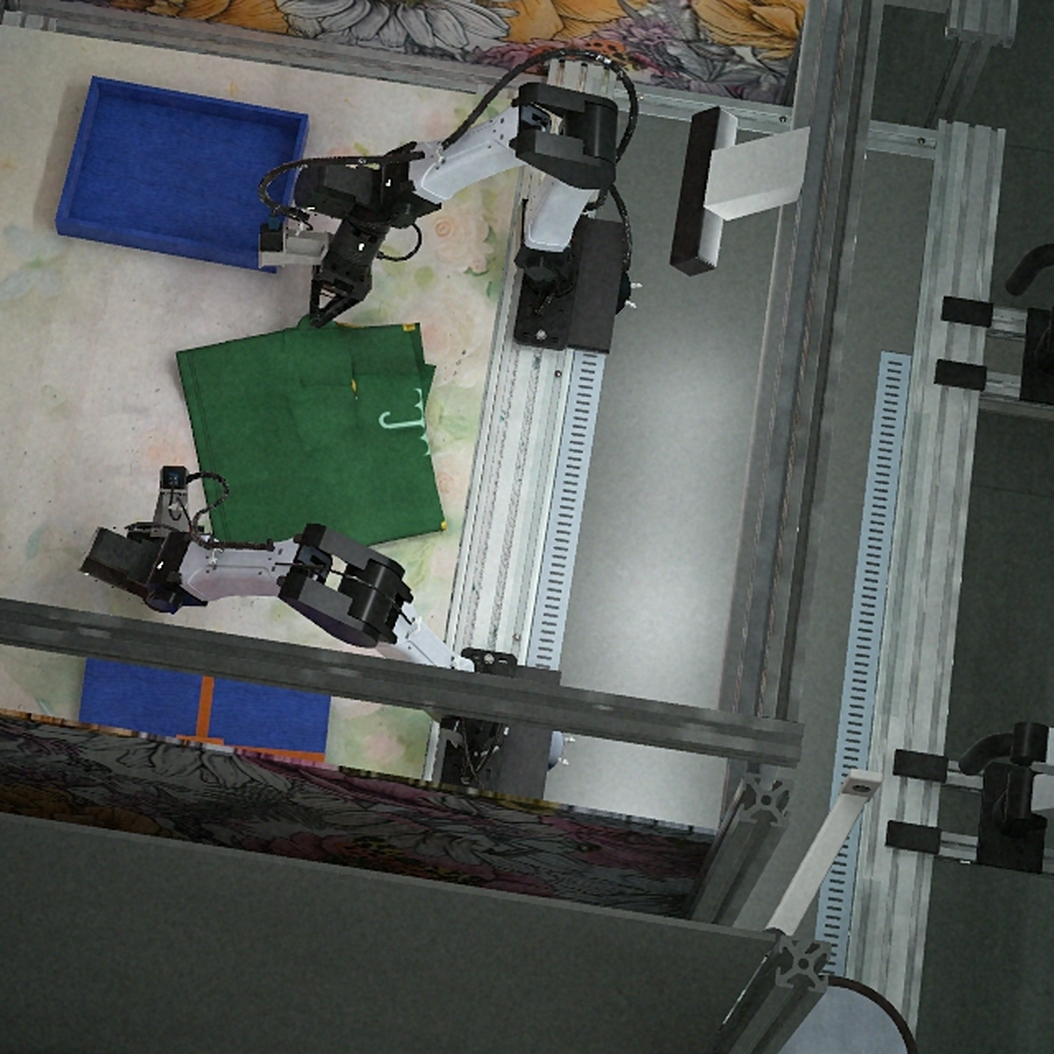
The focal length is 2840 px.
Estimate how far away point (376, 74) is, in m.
3.757
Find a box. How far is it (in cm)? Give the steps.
Location: (162, 177)
Edge pixels: (167, 253), (196, 93)
Size in pixels = sqrt((196 - 167)^2 + (253 - 93)^2) = 163 px
Actual size: about 22.0 cm
Depth = focal length * actual size / size in pixels = 2840 * 22.0 / 163 = 383.3 cm
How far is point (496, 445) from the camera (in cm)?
357.6
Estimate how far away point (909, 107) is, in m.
4.631
